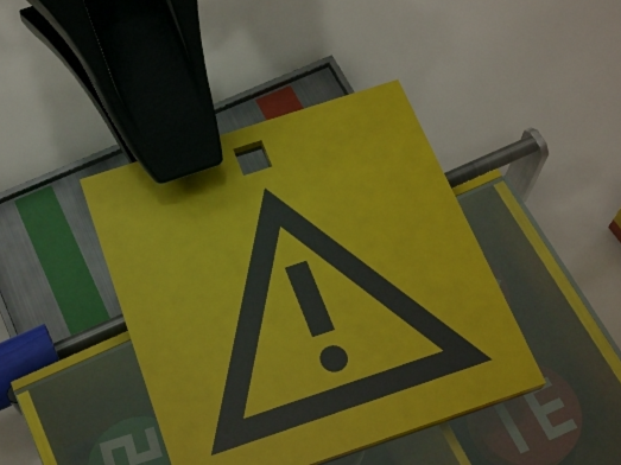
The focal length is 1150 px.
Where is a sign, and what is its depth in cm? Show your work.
Position in the image: (277, 276)
Edges: (133, 343), (473, 234)
Size in the image = sqrt((473 - 133)^2 + (343 - 234)^2) = 357 px
Real size: about 10.6 cm
Depth = focal length * real size / size in the image = 1150 * 10.6 / 357 = 34.1 cm
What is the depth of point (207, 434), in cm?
31.9
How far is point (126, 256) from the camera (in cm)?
34.3
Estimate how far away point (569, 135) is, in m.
0.461
